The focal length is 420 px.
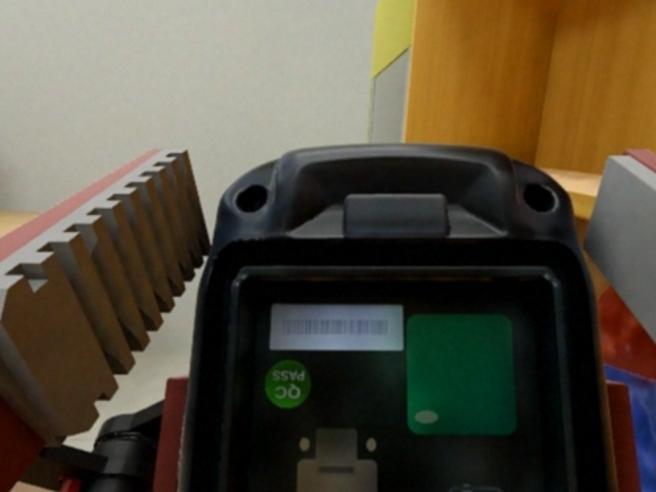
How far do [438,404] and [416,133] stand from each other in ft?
2.698

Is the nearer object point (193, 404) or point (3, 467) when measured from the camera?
point (3, 467)

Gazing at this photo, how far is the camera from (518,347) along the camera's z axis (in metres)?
0.070

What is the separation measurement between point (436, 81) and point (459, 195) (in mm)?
833

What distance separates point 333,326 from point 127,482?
0.416 m

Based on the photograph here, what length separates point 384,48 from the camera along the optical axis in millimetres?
1130

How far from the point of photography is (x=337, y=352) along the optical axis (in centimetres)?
7.5

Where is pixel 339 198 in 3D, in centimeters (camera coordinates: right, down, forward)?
(0.3, -0.8, 7.0)

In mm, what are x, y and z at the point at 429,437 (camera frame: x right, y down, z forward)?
(18, 33, 70)

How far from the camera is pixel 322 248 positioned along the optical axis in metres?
0.074

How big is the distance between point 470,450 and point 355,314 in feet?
0.099

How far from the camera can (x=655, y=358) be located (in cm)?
47.8

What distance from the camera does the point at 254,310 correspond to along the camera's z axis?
7.7 centimetres

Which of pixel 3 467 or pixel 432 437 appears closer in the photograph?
pixel 3 467

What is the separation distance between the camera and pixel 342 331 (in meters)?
0.075

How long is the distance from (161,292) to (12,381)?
0.023 metres

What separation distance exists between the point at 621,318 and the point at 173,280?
0.619 m

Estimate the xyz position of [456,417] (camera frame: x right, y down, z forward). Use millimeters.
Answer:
(23, 30, 70)

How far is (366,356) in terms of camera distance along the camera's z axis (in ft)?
0.243

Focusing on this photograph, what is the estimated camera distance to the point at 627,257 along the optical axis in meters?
0.057
